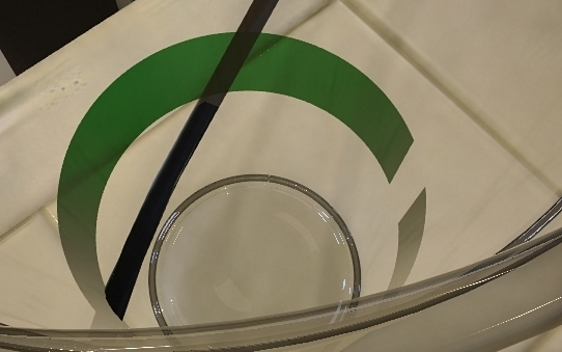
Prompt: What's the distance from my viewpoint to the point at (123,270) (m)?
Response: Around 0.130 m.

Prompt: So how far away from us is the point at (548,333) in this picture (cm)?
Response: Around 17.0 cm.

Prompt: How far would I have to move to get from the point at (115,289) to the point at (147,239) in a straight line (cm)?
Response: Around 1.2 cm.

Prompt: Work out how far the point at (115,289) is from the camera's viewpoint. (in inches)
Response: Around 5.0 in.

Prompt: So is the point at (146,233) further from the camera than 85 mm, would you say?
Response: Yes.

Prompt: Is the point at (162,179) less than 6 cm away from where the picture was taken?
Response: No.

